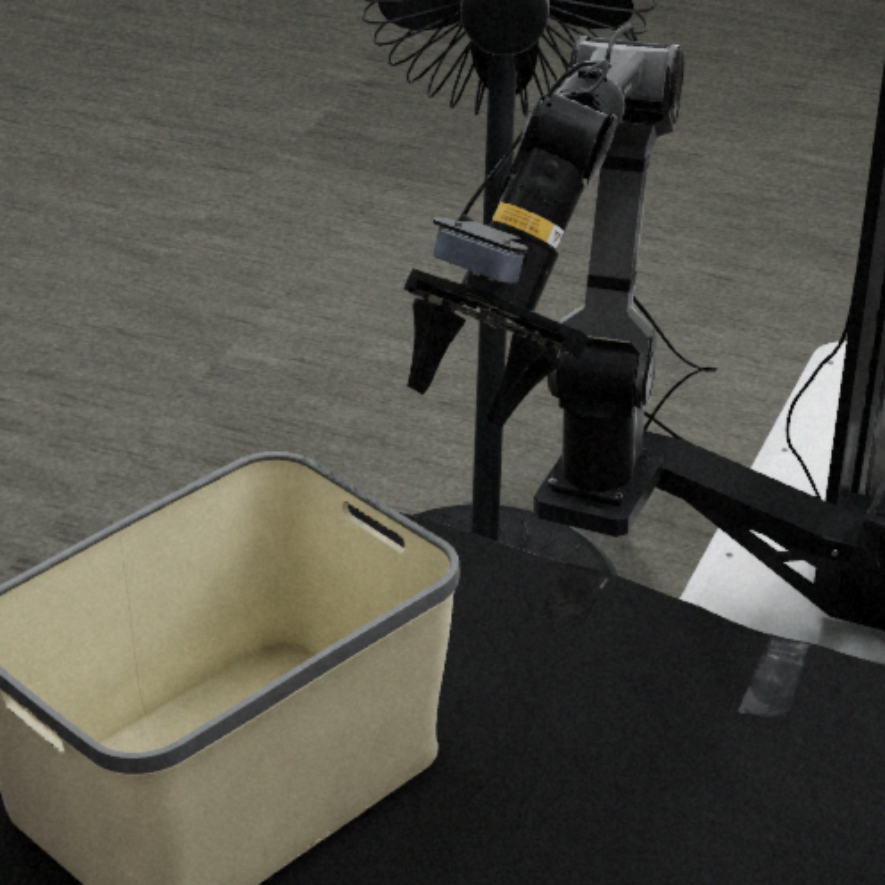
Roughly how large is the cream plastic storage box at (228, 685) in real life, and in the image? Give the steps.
Real size ≈ 40.5 cm
Endpoints: (5, 805), (458, 562)
Apparent size = √((458 - 5)² + (805 - 562)²) = 514 px
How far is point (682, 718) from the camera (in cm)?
167.2
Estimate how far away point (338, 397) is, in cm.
347.6
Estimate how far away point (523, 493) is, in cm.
324.5
